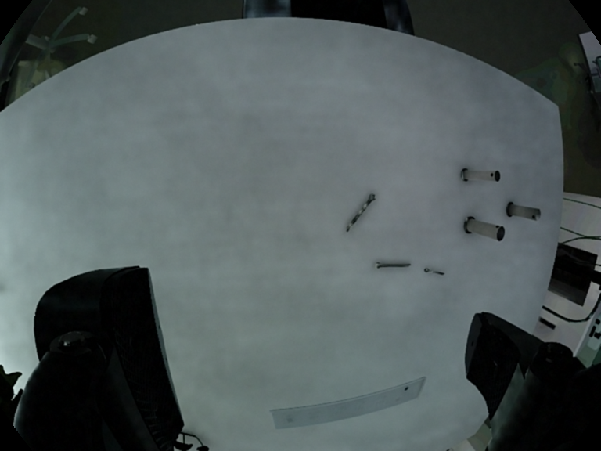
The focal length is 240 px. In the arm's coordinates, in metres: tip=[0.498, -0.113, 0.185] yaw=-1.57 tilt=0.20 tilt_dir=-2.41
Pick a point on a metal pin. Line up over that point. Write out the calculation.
Metal pin: pixel (476, 174)
Spot straight below the gripper: (284, 229)
Gap right in the image ≈ 0.251 m
Gap up in the image ≈ 0.074 m
Image right, in the arm's axes = (cos(yaw), sin(yaw)) = (cos(-1.57), sin(-1.57)) = (0.001, -1.000)
Image up, in the arm's axes = (-sin(yaw), cos(yaw)) = (1.000, 0.001)
Move = gap right × image right + gap up × image up = 0.251 × (0.001, -1.000) + 0.074 × (1.000, 0.001) = (0.074, -0.251) m
New position = tip + move = (0.498, -0.113) + (0.074, -0.251) = (0.572, -0.364) m
Distance to move = √(0.074² + (-0.251)²) = 0.262 m
Lined up to begin with (within 0.02 m)? 0.262 ≥ 0.02, so no
